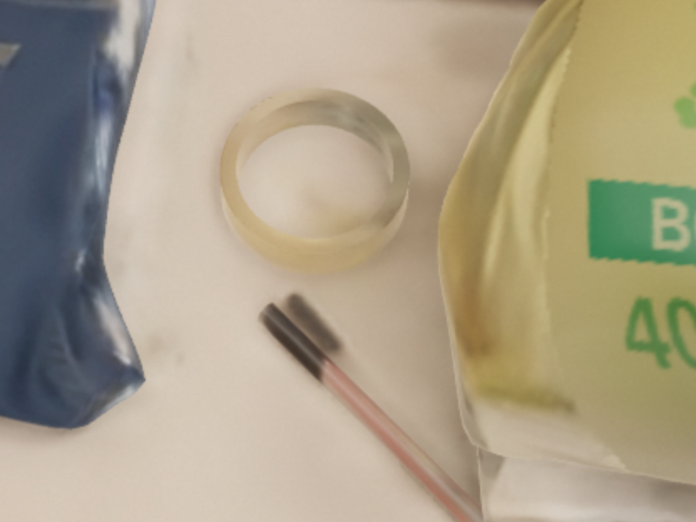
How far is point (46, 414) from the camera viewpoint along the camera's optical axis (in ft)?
2.954

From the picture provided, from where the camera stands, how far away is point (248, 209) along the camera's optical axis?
94.5 centimetres

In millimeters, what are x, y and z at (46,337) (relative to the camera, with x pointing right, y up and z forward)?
(-137, -35, 898)

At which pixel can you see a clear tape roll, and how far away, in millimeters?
[253, 124], 965 millimeters

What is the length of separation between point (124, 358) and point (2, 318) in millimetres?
58

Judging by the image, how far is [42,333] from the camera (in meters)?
0.898

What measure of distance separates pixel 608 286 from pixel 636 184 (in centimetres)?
4.2

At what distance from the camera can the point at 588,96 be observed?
2.634ft

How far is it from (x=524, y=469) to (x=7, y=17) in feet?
1.089

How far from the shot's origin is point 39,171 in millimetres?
915

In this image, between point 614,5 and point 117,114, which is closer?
point 614,5

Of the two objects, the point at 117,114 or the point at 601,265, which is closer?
the point at 601,265

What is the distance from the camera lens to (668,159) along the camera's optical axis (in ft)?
2.579

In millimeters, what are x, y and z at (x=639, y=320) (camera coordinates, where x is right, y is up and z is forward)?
(116, -24, 787)

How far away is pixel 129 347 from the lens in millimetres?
912

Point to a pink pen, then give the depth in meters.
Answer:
(317,363), 0.924 meters

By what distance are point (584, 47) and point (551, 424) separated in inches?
6.20

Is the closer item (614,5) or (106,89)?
(614,5)

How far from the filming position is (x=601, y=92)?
2.629 feet
